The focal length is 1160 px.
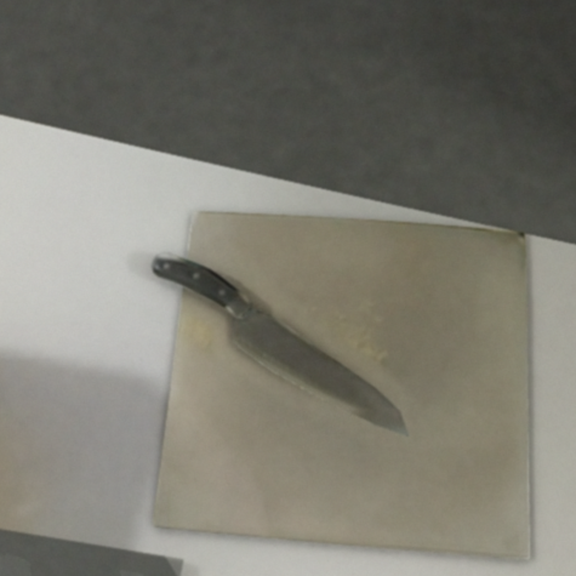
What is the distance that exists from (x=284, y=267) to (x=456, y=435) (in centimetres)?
26.2

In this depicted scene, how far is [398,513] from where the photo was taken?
113.9 cm

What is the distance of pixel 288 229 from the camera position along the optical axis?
129.2 cm

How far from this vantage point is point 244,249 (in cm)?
128.0

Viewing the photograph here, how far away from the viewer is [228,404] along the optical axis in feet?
3.912

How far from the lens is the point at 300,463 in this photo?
116.2 centimetres

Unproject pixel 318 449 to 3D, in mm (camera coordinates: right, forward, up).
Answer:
(31, 1170, -163)

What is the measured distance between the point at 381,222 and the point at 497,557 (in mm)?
388

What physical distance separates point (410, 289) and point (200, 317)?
22.9cm

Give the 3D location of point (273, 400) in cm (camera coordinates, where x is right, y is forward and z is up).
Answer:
(-1.5, 119.4, -11.6)

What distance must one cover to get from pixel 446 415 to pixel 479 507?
100mm

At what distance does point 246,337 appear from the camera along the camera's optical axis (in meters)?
1.220

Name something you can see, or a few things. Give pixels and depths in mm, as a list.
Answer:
- black handled knife [307,372]: 1206 mm
- beige cutting board [323,283]: 1260 mm

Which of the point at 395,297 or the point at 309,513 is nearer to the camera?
the point at 309,513

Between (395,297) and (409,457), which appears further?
(395,297)

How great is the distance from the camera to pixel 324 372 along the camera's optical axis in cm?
120.6

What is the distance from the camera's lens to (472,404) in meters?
1.194
